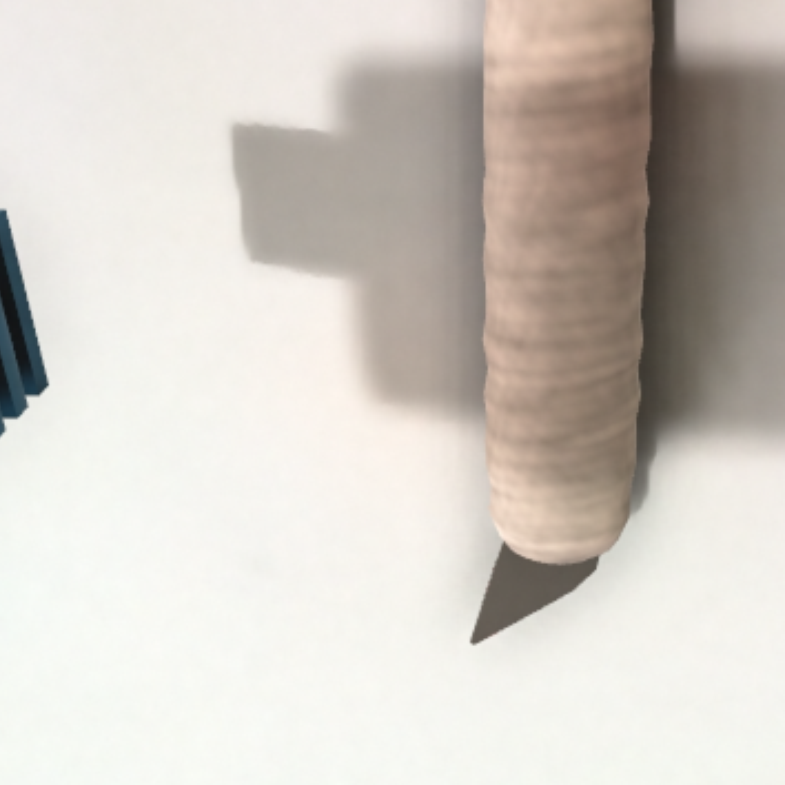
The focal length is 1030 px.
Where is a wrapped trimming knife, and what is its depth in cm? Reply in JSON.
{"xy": [593, 78], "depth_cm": 10.2}
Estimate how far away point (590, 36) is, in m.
0.10
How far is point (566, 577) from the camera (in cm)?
13.8
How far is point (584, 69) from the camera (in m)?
0.10
